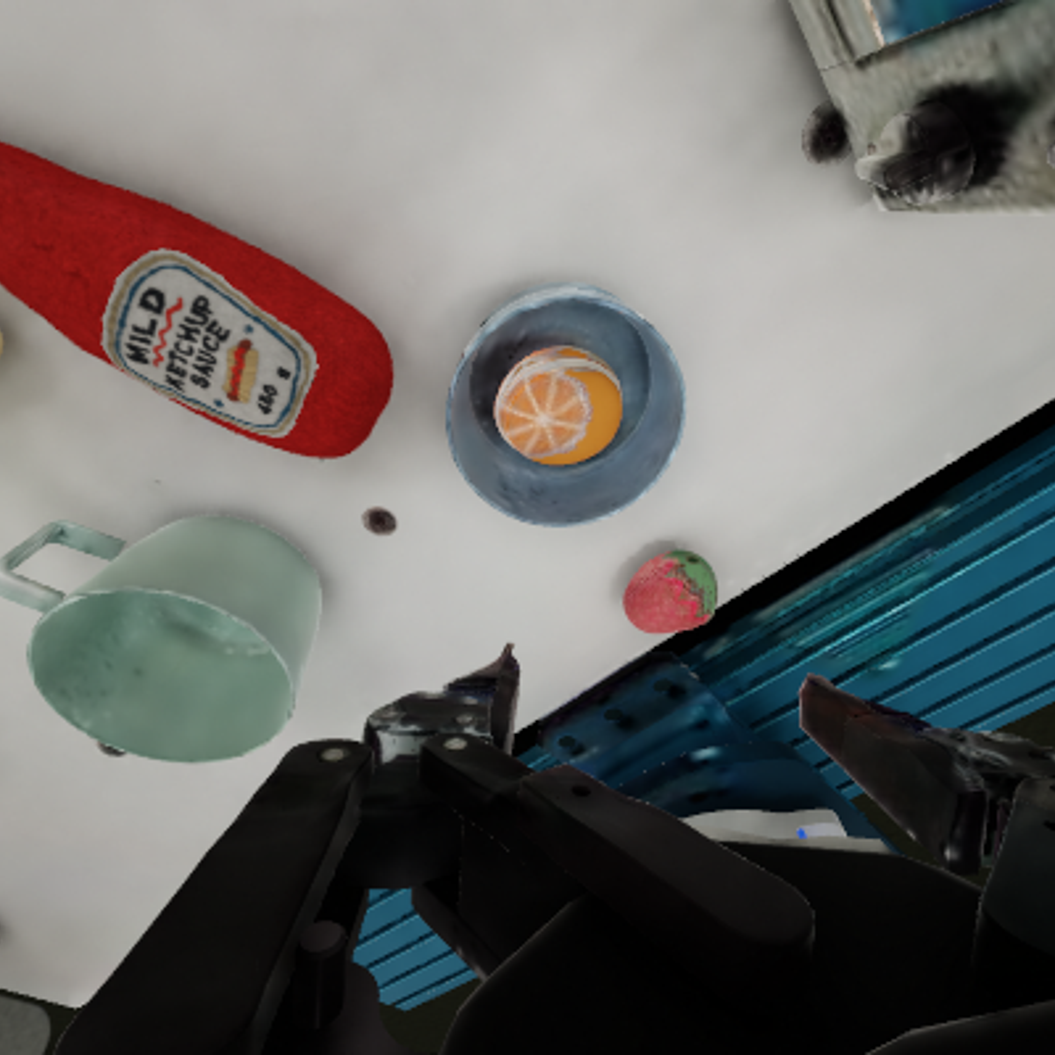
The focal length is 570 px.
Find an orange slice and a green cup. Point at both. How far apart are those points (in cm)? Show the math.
Orange slice: at (568, 420), depth ~ 27.7 cm
Green cup: at (196, 679), depth ~ 36.7 cm
Offset across the image ~ 27.7 cm
Depth offset = 36.7 - 27.7 = 9.0 cm
Distance = sqrt(offset across the image**2 + depth offset**2) = sqrt(27.7**2 + 9.0**2) = 29.1 cm
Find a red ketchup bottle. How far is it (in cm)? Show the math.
Position in the image: (167, 333)
Edges: (54, 326), (126, 190)
Size in the image = sqrt((126 - 54)**2 + (326 - 190)**2) = 154 px
Physical size ~ 6.4 cm
Distance from the camera = focal length * physical size / size in the image = 570 * 6.4 / 154 = 23.7 cm
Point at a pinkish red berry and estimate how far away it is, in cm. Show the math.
Position in the image: (679, 605)
Edges: (625, 590), (716, 590)
Size in the image = 716 - 625 = 91 px
Physical size ~ 5.5 cm
Distance from the camera = focal length * physical size / size in the image = 570 * 5.5 / 91 = 34.5 cm
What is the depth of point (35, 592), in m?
0.27
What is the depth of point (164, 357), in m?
0.23
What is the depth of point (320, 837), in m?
0.07
